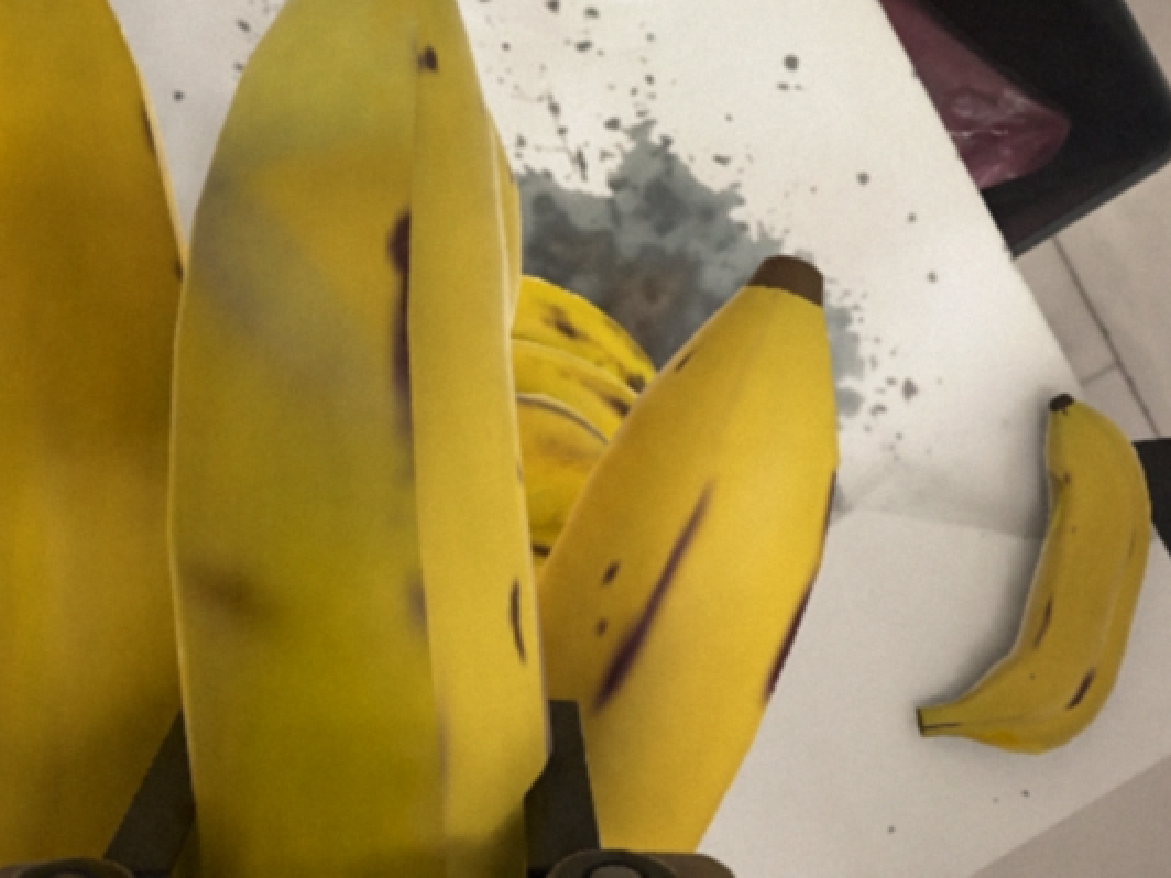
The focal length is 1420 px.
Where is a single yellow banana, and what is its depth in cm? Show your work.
Pixel: (1084, 670)
Edge pixels: (994, 745), (1127, 438)
Span in the image = sqrt((1127 - 994)^2 + (745 - 438)^2) = 335 px
True span: about 12.7 cm
Depth = focal length * true span / span in the image = 1420 * 12.7 / 335 = 53.8 cm
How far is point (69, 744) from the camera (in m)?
0.158
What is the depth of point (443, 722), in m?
0.124
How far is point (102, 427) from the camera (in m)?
0.157
